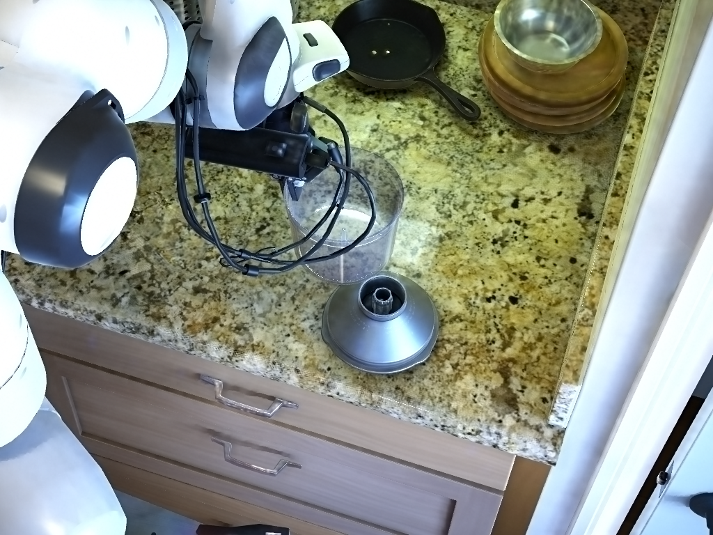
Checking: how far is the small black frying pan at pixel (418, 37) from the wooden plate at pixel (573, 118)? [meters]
0.26 meters

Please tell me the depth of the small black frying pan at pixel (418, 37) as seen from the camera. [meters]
1.79 meters

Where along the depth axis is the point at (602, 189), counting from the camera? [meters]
1.66 meters

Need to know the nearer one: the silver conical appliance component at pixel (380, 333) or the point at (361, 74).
the silver conical appliance component at pixel (380, 333)

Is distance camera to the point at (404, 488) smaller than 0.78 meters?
no

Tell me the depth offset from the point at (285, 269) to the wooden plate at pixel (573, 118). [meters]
0.39 meters

